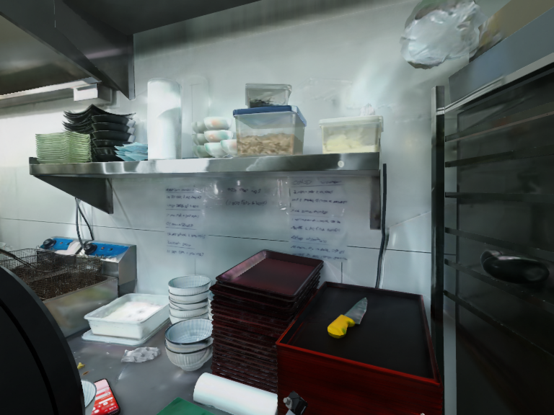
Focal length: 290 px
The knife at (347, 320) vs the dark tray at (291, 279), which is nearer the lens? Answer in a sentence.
It's the knife.
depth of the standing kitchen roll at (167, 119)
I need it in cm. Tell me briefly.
85.1 cm, roughly.
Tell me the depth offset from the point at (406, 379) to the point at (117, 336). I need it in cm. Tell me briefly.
53.4 cm, approximately.
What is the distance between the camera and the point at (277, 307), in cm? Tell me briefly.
Estimated at 68.7 cm.
